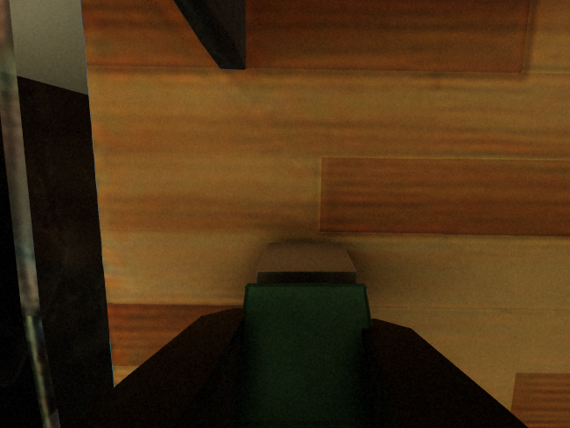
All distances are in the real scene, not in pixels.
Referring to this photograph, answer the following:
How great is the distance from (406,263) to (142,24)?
13.3 cm

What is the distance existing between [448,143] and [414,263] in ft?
0.159

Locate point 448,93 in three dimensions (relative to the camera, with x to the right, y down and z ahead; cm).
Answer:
(6.1, -4.5, 9.2)

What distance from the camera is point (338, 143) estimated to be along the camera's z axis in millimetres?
98

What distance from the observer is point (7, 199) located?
0.640 feet

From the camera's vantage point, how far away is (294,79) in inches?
3.73

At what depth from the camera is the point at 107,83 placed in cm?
10.0

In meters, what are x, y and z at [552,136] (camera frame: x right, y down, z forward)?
(0.101, -0.029, 0.092)

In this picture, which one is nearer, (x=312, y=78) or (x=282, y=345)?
(x=282, y=345)

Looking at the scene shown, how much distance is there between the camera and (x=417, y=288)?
0.107m

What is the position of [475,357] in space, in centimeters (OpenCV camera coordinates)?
(8.1, 6.1, 11.1)

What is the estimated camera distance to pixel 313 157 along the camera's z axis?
100mm

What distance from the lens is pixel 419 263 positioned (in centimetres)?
10.5

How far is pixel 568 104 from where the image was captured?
0.090m

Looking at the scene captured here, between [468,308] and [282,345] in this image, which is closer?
[282,345]

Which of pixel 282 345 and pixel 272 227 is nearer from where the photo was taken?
pixel 282 345

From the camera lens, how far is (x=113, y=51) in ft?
0.319

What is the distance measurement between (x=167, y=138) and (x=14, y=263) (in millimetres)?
172

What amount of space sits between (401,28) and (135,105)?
0.332 ft

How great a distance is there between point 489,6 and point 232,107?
0.324 feet

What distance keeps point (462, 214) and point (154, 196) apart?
0.121m
